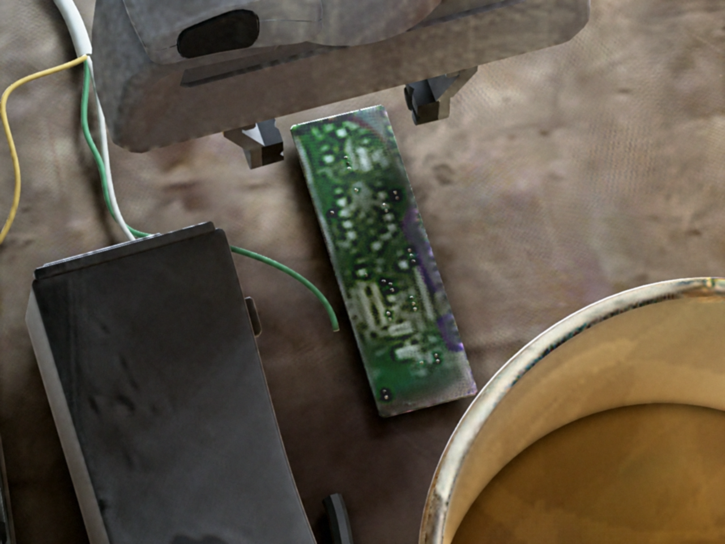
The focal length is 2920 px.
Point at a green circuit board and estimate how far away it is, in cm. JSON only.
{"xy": [349, 187], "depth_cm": 123.8}
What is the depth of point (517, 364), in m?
1.024
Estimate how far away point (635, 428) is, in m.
1.129
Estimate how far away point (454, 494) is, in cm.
102.5
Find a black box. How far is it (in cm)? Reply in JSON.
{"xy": [173, 327], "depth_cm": 114.9}
